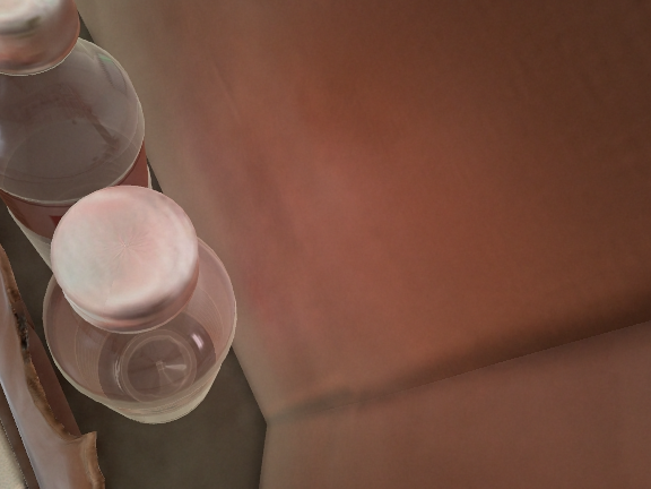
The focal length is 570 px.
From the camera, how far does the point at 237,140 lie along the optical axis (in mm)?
174

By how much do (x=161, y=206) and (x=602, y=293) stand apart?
10.5 cm

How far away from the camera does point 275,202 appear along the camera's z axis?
6.39 inches

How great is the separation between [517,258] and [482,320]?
0.016m

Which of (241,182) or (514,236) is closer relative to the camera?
(514,236)

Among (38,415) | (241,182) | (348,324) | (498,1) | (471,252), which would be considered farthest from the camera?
(241,182)

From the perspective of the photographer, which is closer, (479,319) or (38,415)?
(479,319)

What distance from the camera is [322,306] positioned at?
0.513 ft

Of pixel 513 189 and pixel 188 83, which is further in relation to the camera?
pixel 188 83

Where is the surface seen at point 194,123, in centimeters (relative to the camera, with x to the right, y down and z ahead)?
(-5.0, -4.6, 21.8)

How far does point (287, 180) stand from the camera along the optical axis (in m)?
0.144

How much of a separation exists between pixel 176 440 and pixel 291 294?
188mm

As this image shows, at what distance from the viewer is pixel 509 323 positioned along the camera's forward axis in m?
0.079

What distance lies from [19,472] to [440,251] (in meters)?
0.163

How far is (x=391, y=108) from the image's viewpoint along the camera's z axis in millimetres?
87

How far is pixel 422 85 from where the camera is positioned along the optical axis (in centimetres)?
7.8

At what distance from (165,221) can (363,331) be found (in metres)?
0.054

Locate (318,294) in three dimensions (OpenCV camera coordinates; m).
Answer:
(-0.002, 0.014, 0.156)

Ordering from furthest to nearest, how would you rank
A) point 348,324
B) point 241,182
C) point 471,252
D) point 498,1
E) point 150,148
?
point 150,148
point 241,182
point 348,324
point 471,252
point 498,1

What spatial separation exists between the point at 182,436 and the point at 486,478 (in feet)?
0.911

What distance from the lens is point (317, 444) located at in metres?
0.207

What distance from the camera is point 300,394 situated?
22.6cm

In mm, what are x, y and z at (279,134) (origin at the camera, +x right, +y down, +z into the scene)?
(-11, -27, 137)
